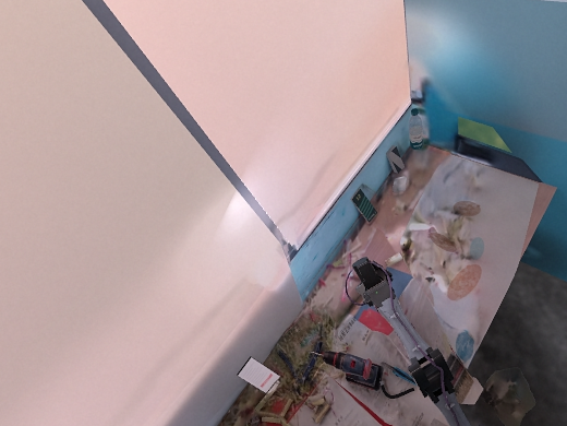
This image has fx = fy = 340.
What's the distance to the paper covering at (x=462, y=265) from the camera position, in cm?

approx. 122.5 cm

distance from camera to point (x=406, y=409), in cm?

approx. 106.3 cm

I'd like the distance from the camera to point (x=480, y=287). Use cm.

approx. 116.1 cm

